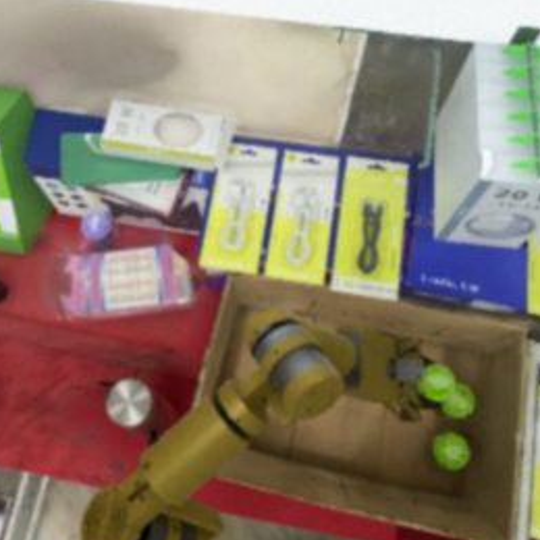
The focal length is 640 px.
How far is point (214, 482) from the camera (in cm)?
127.0
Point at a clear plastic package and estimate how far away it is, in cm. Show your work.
Position in the image: (160, 283)
Edges: (56, 290), (190, 273)
Apparent size = sqrt((190 - 56)^2 + (290 - 273)^2) = 135 px
Actual size ≈ 23.6 cm
Depth = focal length * actual size / apparent size = 640 * 23.6 / 135 = 111.9 cm
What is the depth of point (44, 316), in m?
1.13
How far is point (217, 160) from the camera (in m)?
0.93
